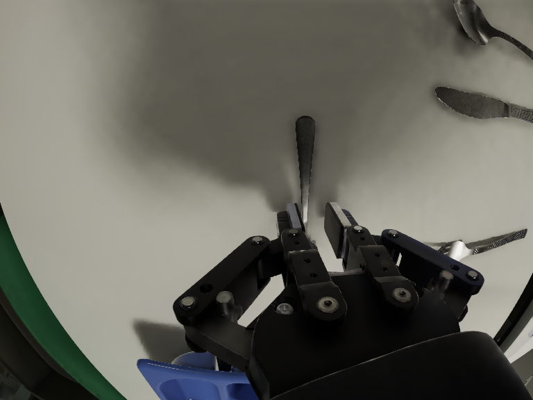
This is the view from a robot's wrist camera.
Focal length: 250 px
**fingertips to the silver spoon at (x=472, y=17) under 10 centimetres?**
nope

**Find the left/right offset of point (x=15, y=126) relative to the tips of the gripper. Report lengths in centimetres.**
27.2 centimetres left

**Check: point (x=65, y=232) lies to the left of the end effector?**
yep

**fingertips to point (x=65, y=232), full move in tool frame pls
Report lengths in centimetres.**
22.6 centimetres left, 2.5 centimetres down and 0.9 centimetres forward

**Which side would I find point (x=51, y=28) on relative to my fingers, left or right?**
left

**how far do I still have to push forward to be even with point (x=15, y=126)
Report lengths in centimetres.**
~0.9 centimetres

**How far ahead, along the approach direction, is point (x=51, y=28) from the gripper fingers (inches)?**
~0.3 inches

